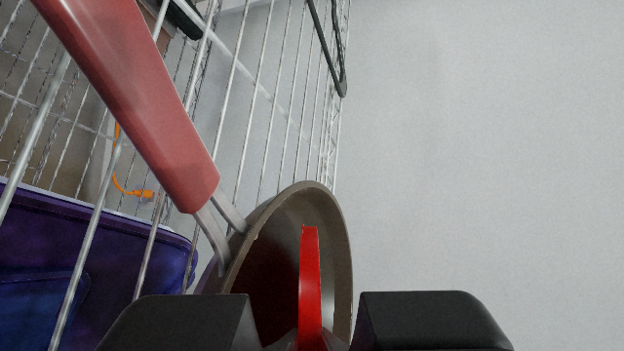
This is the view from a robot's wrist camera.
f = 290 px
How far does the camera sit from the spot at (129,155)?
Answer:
The spot at (129,155) sits about 100.2 centimeters away.
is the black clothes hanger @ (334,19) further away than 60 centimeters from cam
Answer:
No.
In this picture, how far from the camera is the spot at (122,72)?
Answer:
Close to 9.1 centimeters.
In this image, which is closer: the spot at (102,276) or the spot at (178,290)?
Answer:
That would be the spot at (102,276).
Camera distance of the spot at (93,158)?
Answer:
Depth: 102.3 centimeters.
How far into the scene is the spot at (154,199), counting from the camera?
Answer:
Looks like 89.4 centimeters.
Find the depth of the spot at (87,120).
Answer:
That's 103.5 centimeters.
